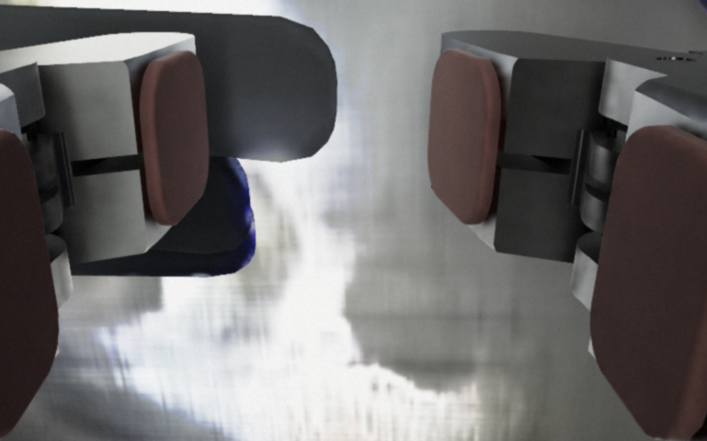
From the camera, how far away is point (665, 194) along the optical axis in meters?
0.066

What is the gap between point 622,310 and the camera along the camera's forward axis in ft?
0.246

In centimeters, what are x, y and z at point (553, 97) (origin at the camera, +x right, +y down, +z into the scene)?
(3.1, -1.9, 10.7)

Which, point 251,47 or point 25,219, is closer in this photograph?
point 25,219

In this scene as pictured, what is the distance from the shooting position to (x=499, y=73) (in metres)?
0.112

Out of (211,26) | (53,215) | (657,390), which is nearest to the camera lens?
(657,390)

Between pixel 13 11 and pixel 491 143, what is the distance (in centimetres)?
12.7

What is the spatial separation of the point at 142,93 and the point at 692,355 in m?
0.087

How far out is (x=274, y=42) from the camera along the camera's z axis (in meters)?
0.164

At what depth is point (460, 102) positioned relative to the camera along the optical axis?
4.87 inches

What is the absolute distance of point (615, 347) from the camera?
7.7 centimetres

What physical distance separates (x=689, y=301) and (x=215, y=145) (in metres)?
0.131

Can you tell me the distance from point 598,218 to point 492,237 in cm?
2.3

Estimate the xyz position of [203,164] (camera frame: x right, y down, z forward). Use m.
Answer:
(-0.031, -0.012, 0.138)

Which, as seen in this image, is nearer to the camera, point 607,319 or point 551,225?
point 607,319

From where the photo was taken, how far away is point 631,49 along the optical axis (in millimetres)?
118

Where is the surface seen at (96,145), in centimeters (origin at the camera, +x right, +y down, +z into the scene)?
(-4.1, -1.2, 10.5)

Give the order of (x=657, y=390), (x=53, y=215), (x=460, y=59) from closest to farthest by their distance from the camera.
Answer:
(x=657, y=390) → (x=53, y=215) → (x=460, y=59)

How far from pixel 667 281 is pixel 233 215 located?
0.417 ft

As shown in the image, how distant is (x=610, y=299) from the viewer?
78mm

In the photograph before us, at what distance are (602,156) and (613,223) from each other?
0.074 feet

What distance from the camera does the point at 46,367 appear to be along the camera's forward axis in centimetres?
7.6
